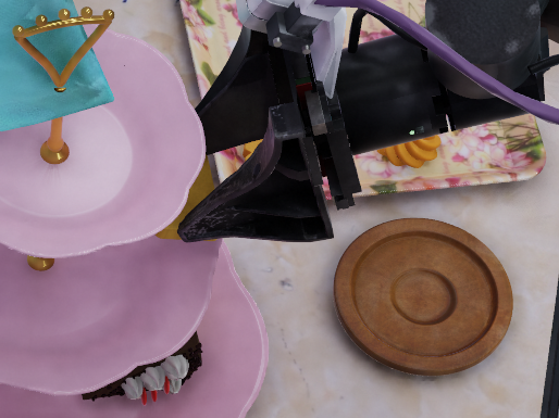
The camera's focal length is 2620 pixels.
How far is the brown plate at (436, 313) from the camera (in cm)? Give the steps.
Real size ≈ 11.2 cm
Edges: (332, 296), (513, 296)
Size in the image = 513 - 332 = 181 px
Distance from the camera = focal length · real size / size in the image = 2620 · 11.2 / 181 = 162.1 cm
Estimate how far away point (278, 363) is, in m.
1.574
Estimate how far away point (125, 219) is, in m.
1.364
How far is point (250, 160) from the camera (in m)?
1.380
